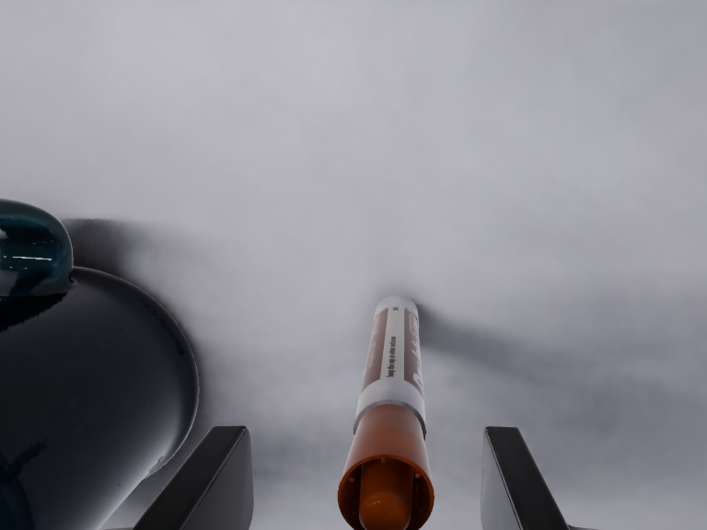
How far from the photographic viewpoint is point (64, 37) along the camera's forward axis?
0.639 ft

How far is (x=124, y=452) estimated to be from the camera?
0.17 metres

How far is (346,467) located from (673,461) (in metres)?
0.19

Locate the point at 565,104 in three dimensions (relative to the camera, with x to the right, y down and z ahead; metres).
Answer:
(0.082, -0.062, 0.179)

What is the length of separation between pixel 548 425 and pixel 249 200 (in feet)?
0.52

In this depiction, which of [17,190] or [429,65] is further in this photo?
[17,190]

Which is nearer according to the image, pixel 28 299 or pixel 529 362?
pixel 28 299

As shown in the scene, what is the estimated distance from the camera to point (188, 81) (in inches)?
7.60

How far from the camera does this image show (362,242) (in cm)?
19.8

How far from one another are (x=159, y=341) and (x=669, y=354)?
211mm

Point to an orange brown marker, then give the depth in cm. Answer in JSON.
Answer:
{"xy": [387, 364], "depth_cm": 12.9}

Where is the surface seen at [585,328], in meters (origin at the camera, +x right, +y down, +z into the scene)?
(0.098, 0.027, 0.194)

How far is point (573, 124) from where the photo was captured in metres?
0.18

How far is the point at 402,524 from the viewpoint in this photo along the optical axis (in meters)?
0.08

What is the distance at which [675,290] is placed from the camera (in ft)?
0.61

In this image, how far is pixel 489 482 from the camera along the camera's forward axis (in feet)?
0.29
